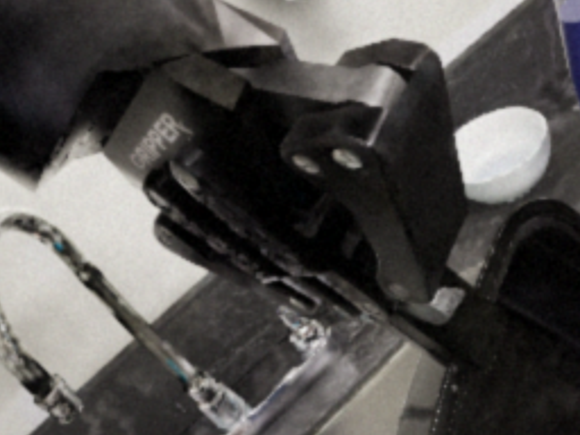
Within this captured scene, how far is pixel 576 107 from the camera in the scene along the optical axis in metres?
0.63

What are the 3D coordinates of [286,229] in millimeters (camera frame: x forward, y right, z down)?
(142, -1, 3)

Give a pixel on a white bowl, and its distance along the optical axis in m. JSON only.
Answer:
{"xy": [517, 148], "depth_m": 0.621}

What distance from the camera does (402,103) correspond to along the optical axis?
10.3 cm

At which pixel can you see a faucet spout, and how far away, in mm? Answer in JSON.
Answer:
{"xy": [46, 399], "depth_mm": 334}

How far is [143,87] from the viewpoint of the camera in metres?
0.12

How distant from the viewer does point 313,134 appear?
107 mm

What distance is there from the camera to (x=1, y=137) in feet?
0.39

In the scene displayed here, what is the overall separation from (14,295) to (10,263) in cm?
2.9

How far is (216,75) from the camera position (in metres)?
0.12

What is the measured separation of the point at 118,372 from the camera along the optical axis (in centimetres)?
55.8

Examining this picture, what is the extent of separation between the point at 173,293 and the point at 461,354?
17.29 inches

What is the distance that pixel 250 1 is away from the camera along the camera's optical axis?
537 mm

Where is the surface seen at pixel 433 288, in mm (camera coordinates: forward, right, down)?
(138, 32, 17)

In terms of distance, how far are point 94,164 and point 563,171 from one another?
44.0 centimetres
